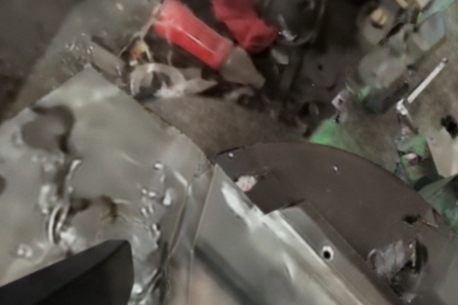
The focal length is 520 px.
Guess how far pixel [76, 140] is from the lens. (Unit: centimeters) Just the number.

26.4

left or right to line up w/ pixel [16, 119]?

left

How far in the gripper's pointing direction does pixel [16, 119] lie beyond the fingertips? (Unit: centimeters) Just the number.

14.6

Compared with the jaws, is pixel [76, 140] on the left or the right?

left

